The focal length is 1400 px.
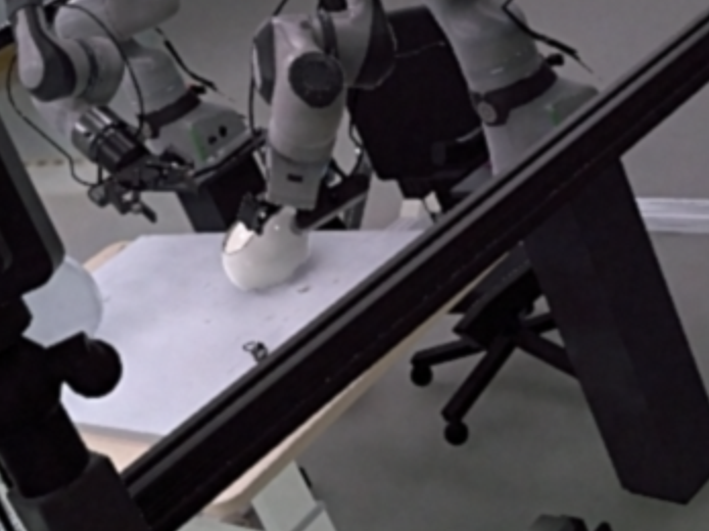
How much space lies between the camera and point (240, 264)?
2086 millimetres

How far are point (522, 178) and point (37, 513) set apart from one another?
0.439m

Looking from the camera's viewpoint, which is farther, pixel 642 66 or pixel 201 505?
pixel 642 66

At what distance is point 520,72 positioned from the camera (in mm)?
1954

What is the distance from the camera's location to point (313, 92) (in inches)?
65.79

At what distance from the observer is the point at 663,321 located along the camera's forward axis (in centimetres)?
217.3

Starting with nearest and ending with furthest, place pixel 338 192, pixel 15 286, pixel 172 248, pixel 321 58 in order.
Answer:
pixel 15 286 < pixel 321 58 < pixel 338 192 < pixel 172 248

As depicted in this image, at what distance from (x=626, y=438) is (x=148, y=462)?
4.854 feet

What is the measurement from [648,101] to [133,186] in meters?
1.251

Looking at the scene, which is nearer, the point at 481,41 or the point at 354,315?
the point at 354,315

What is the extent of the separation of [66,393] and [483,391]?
3.049 ft

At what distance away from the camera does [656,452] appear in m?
2.208

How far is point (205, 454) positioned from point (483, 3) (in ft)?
4.002

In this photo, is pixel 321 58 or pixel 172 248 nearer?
pixel 321 58

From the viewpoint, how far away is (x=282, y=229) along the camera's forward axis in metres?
2.084

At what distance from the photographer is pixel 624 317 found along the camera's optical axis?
2115 millimetres

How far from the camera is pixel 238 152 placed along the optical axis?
276.3 cm

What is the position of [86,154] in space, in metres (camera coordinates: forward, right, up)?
(2.303, -0.440, 0.183)

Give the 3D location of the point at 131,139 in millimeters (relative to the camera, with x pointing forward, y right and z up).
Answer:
(2285, -363, 205)

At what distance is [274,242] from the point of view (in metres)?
2.073

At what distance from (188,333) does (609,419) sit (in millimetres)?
692

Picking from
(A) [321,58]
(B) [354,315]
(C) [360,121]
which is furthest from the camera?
(C) [360,121]

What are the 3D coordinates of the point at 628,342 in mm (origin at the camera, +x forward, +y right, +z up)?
(2124, 415, -116)
